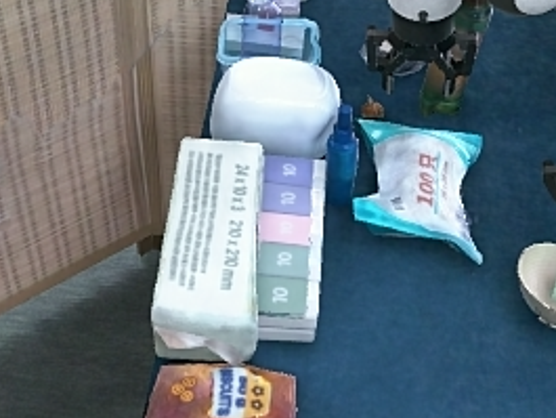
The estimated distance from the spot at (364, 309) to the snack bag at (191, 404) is 253mm.
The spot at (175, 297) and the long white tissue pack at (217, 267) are 65mm apart.
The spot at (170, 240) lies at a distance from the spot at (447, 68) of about 412mm.
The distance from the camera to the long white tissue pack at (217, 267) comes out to 1151mm.
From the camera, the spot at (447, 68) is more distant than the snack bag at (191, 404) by 212mm.
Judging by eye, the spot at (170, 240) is 1175mm from the camera.
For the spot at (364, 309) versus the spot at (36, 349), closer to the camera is the spot at (364, 309).
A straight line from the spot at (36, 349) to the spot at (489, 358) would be 1195mm long.
